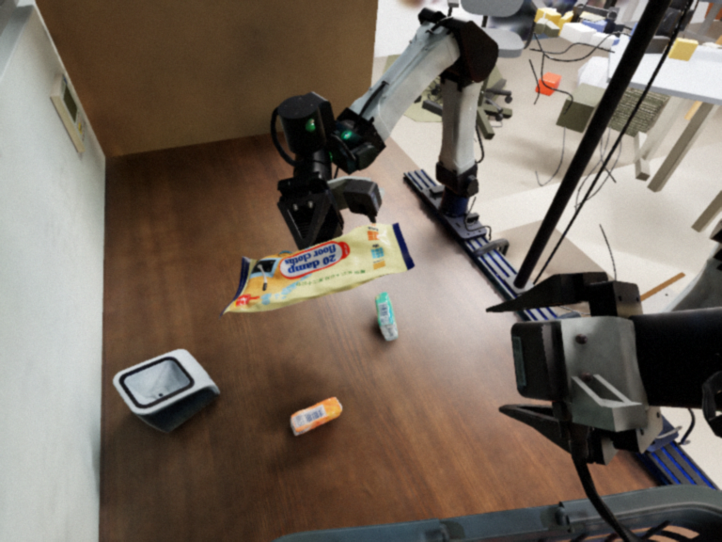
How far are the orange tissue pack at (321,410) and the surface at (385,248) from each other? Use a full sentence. The distance of the orange tissue pack at (321,410) from the surface at (385,248) is about 27.3 centimetres.
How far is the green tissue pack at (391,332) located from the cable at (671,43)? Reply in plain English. Straight-line distance, the green tissue pack at (391,332) to the cable at (671,43): 55.2 centimetres.
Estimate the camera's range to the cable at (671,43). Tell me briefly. The depth of the cable at (671,43) is 49.3 centimetres.
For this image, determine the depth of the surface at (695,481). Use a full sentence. The surface at (695,481) lies at roughly 57.7 centimetres from the camera.
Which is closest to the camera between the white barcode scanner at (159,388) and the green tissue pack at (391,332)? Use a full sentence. Comparing how far the white barcode scanner at (159,388) and the green tissue pack at (391,332) are from the camera, the nearer is the white barcode scanner.
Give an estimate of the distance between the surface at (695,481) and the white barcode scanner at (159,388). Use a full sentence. The segment joining the surface at (695,481) and the white barcode scanner at (159,388) has a length of 79.0 centimetres.
